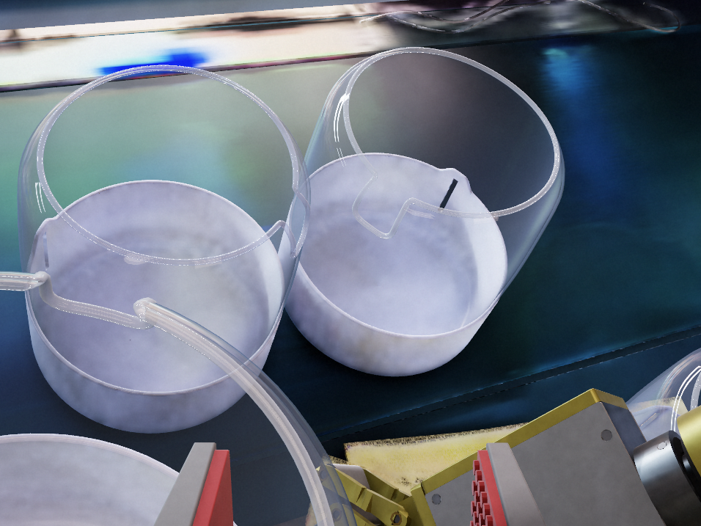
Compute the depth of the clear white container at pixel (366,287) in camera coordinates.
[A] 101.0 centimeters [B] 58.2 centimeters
B
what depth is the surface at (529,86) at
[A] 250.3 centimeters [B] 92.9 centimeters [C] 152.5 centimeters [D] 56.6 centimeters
B
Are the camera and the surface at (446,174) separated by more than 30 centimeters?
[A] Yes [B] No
A
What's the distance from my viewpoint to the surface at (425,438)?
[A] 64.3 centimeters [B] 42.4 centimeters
A
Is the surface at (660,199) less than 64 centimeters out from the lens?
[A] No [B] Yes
A
